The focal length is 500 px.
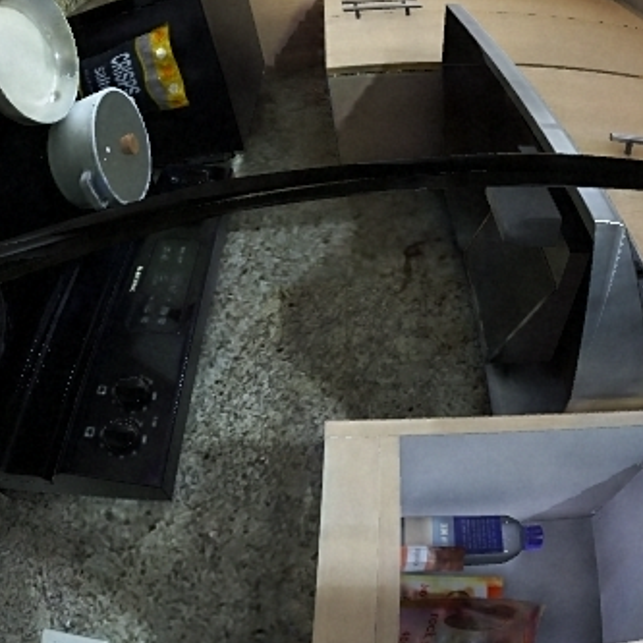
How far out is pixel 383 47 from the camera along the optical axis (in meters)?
0.983

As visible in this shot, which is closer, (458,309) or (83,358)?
(83,358)

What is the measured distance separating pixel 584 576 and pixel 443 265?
0.605 meters

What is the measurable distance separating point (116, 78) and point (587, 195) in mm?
972

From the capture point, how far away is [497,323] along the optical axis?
2.604 ft

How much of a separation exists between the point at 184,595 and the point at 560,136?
718 mm

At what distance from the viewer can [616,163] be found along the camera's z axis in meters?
0.097

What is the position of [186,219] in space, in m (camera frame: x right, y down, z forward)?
(-0.030, -0.023, 0.109)

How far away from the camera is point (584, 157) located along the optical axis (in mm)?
100

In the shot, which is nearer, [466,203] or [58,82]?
[58,82]

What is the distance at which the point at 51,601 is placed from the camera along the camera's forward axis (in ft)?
1.967

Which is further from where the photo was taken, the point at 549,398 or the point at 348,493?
the point at 549,398

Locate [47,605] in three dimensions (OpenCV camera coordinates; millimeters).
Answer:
(-411, 426, 595)

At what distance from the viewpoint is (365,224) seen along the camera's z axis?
41.62 inches

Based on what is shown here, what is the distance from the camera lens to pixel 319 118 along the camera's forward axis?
140.3 centimetres

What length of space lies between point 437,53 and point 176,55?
0.570 meters

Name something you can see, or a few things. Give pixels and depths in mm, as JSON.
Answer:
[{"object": "cabinet door", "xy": [576, 10], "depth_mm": 1174}, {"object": "pan", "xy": [26, 35], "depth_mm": 717}]

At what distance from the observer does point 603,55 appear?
0.932 m
